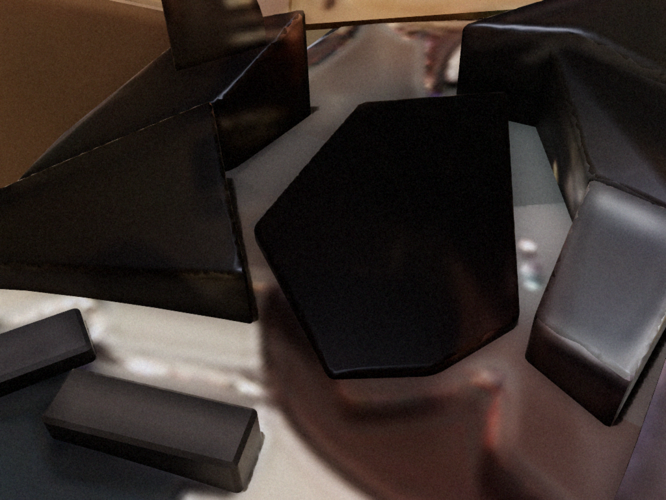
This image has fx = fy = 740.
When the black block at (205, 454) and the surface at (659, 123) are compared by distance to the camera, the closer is the black block at (205, 454).
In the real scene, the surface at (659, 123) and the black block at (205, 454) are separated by 139 mm, point to point.
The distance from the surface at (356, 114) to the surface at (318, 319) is 68 mm.
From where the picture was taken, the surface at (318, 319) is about 176 mm away.
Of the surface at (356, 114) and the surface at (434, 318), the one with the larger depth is the surface at (356, 114).
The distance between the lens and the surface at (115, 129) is 202 mm.
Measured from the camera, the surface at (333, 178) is 201 mm away.
